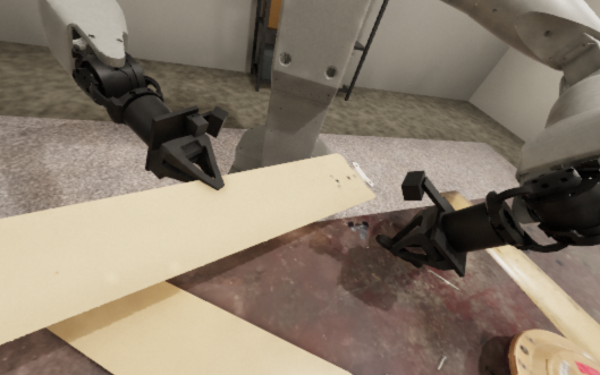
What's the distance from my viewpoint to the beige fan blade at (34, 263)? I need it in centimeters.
19.1 cm.
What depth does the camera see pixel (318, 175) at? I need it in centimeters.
47.4 cm.
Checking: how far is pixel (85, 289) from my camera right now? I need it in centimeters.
19.7 cm.
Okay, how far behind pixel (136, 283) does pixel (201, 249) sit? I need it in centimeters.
5.1 cm.
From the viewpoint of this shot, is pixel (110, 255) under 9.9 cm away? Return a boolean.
False
